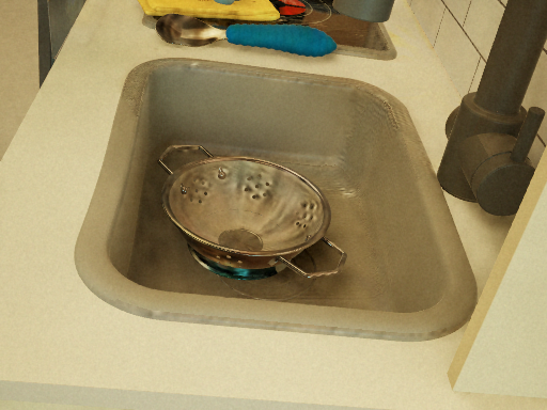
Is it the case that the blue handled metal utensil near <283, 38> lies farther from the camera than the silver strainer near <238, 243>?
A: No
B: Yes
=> B
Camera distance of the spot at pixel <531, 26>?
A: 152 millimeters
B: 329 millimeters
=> B
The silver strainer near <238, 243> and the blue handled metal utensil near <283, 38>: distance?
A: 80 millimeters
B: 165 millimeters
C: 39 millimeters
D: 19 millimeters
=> B
